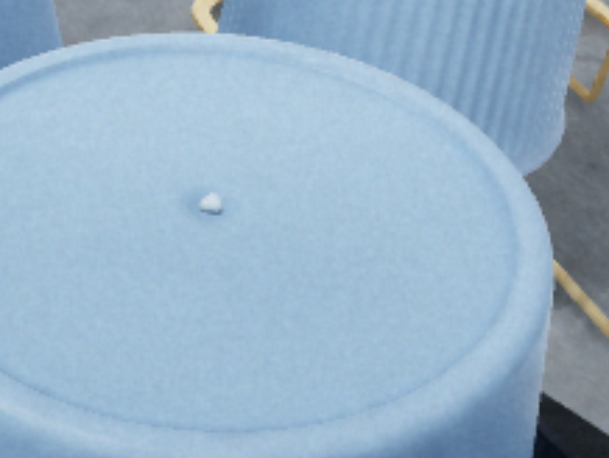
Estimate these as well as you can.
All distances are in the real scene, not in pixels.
<question>I want to know how far the spot at [574, 1] is from the spot at [171, 160].</question>
<answer>Taking depth into account, the spot at [574, 1] and the spot at [171, 160] are 15.4cm apart.</answer>
<question>For this image, determine the depth of the spot at [171, 160].</question>
<answer>In camera coordinates, the spot at [171, 160] has a depth of 9.9cm.</answer>
<question>Identify the one closer to the camera: the spot at [574, 1] or the spot at [177, 392].</question>
<answer>Looking at the spot at [574, 1] and the spot at [177, 392], what sits nearer the lens is the spot at [177, 392].</answer>
<question>Give me the depth of the spot at [79, 370].</question>
<answer>The camera is separated from the spot at [79, 370] by 7.9cm.</answer>
